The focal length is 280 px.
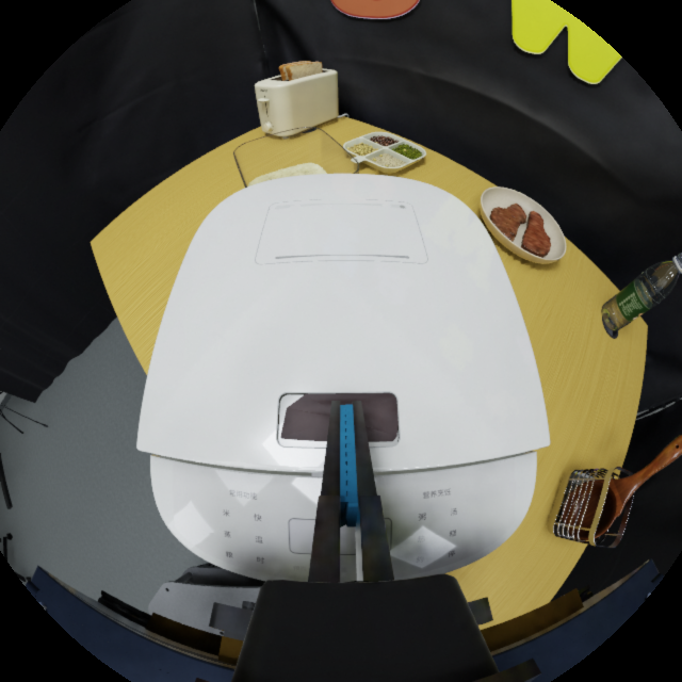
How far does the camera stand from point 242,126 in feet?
2.633

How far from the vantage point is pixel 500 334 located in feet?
0.481

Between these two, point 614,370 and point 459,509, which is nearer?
point 459,509

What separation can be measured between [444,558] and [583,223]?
0.819 m

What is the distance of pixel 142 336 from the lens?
0.366 metres

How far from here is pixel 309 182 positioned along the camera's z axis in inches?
8.23

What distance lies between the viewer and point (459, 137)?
57.6 centimetres

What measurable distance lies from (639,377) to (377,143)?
0.807 m

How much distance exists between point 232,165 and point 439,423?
70.1 cm

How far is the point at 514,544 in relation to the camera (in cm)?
24.8

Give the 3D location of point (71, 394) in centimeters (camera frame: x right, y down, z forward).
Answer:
(-155.3, 31.1, 102.9)

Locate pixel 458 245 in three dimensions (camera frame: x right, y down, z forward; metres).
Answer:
(0.084, -0.068, 0.176)

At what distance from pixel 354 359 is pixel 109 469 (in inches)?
58.88

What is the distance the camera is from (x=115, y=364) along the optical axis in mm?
1107

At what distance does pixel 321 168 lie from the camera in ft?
1.513

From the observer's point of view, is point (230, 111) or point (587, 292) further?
point (230, 111)

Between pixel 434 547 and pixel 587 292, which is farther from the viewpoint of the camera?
pixel 587 292
